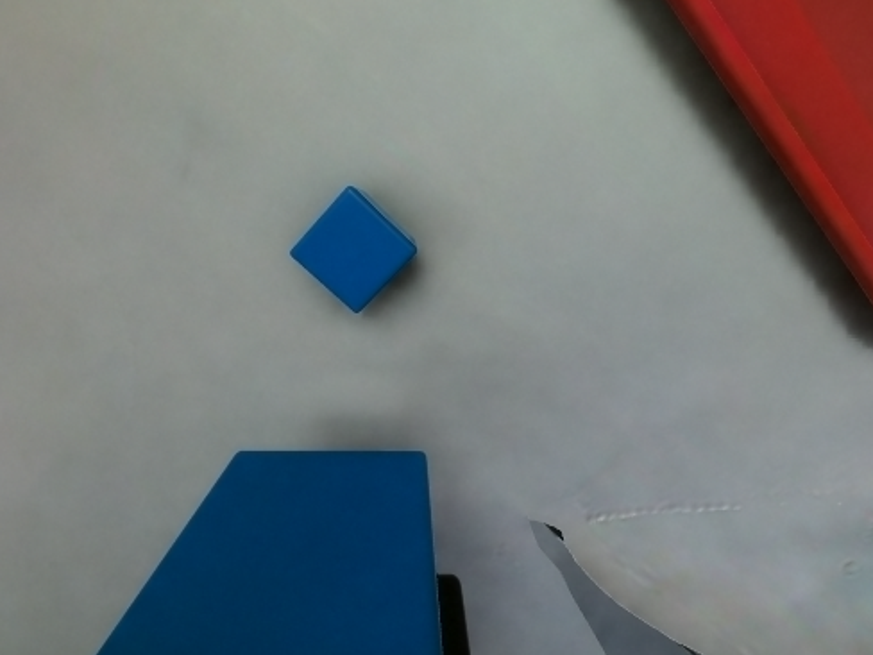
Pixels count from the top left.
For the fingertips to be even with the small blue block located at (380, 249), the arm must advance 2 in.
Lining up the fingers on the small blue block located at (380, 249) means moving them 0 in to the right and 3 in up.
